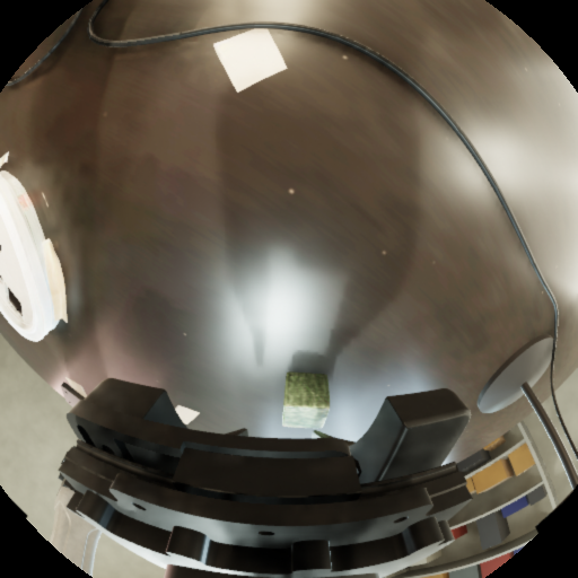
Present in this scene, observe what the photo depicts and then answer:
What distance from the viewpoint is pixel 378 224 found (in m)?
0.11

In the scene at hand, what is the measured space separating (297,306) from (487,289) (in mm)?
130

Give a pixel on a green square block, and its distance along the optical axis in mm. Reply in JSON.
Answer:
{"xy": [308, 410], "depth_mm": 138}

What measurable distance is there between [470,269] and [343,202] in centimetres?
9.0

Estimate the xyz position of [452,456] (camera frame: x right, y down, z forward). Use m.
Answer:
(0.281, 0.289, 0.275)

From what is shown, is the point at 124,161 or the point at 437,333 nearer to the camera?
the point at 124,161

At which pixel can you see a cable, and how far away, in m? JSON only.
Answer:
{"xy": [308, 28], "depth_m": 0.061}

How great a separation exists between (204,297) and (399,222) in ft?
0.38

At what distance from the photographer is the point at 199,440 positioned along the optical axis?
3.3cm

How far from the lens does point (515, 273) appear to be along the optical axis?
0.12m

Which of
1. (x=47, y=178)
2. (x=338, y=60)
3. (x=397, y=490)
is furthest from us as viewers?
(x=47, y=178)

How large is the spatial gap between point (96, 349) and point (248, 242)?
0.620 ft

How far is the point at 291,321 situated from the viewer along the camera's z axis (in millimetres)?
141

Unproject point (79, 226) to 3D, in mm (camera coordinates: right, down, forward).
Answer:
(-141, -42, 115)

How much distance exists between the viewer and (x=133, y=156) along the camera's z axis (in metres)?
0.10

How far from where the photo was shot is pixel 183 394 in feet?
0.62

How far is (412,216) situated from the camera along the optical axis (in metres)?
0.11

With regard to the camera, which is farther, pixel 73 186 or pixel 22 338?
pixel 22 338

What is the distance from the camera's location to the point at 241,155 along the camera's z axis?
9.8cm
